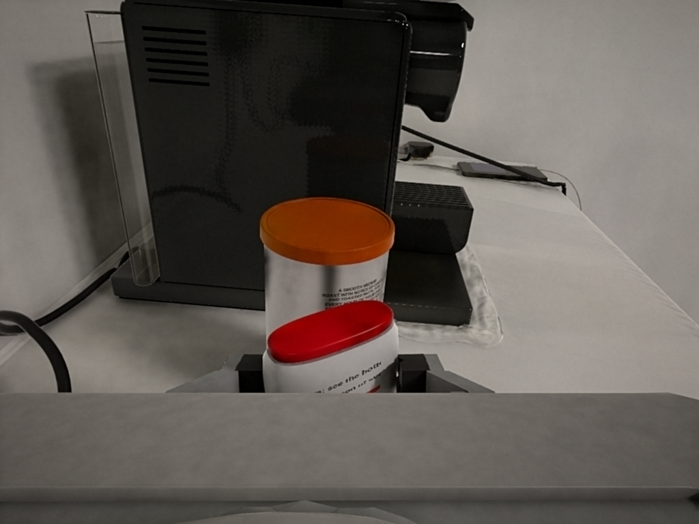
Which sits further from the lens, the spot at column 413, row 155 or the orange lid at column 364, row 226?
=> The spot at column 413, row 155.
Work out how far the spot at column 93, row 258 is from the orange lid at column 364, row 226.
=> 309mm.
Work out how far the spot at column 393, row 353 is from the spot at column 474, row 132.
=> 800mm.
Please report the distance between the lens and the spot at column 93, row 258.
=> 436mm.
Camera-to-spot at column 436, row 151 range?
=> 899mm.
